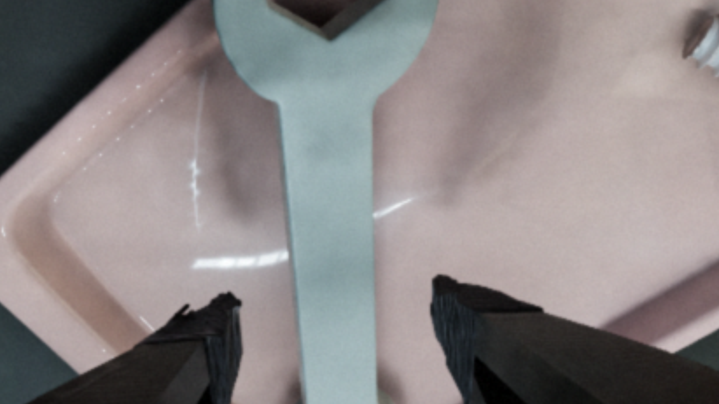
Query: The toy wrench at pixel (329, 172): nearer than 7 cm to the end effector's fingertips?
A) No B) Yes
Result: B
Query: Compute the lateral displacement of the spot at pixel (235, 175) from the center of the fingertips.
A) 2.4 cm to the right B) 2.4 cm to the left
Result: B
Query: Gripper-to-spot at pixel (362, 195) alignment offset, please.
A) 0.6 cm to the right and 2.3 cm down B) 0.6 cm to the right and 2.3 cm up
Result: B
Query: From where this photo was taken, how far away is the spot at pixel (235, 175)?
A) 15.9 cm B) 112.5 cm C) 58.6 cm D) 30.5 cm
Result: A
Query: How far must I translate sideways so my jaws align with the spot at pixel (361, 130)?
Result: 0.5 cm to the right
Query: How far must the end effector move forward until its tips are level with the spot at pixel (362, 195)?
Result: 0.7 cm
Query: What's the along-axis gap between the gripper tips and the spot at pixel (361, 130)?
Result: 0.6 cm
